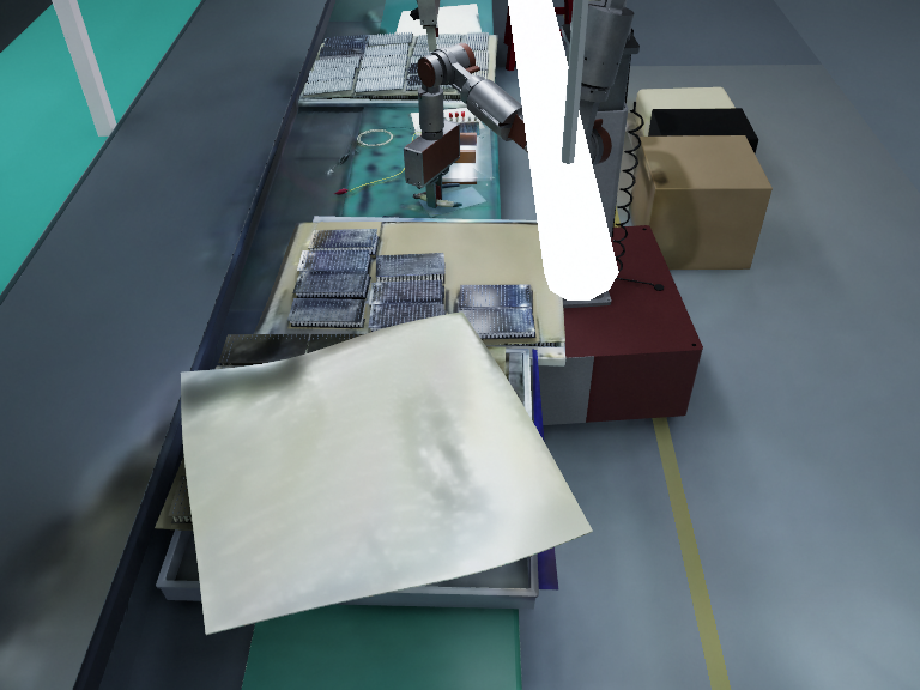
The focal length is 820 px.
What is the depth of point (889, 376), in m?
2.476
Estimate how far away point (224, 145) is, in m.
2.031
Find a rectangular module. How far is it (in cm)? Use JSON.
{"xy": [424, 264], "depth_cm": 160.3}
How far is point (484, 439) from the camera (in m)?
1.151
